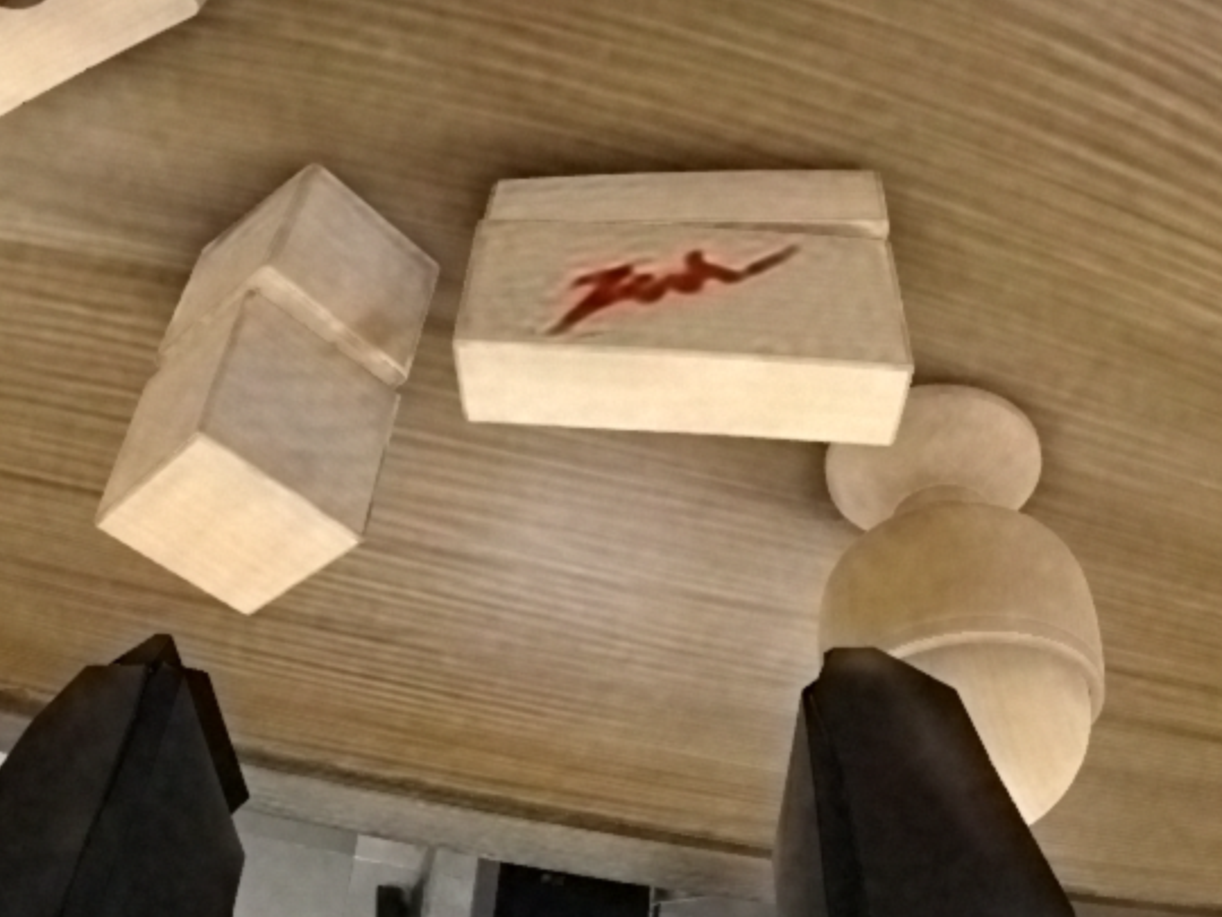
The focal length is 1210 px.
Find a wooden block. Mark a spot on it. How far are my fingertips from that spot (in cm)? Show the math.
Where the fingertips would meet: at (497, 736), depth ≈ 10.8 cm
Wooden block: at (684, 336), depth ≈ 15.6 cm
Ahead = object depth − fingertip depth = 15.6 − 10.8 = 4.8 cm
Right of the fingertips ≈ 2.0 cm
Down from the fingertips ≈ -4.6 cm
Straight-line distance = √(ahead² + right² + down²) = √(4.8² + 2.0² + (-4.6)²) = 6.9 cm
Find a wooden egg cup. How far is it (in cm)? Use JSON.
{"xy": [967, 526], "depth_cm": 18.7}
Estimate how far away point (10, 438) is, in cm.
24.1
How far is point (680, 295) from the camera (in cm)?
16.1
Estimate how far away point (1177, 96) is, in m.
0.16
